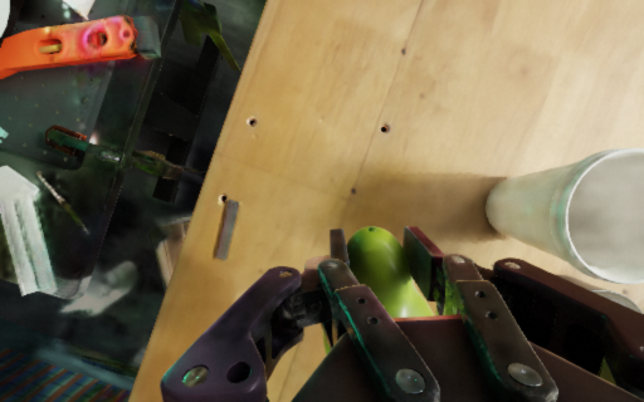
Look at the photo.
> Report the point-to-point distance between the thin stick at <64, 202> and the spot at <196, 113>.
roughly 0.716 m
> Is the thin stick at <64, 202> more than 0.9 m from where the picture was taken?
no
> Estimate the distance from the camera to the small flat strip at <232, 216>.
roughly 0.305 m
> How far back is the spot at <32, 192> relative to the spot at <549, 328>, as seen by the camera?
roughly 0.279 m
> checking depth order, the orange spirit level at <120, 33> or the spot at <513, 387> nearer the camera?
the spot at <513, 387>
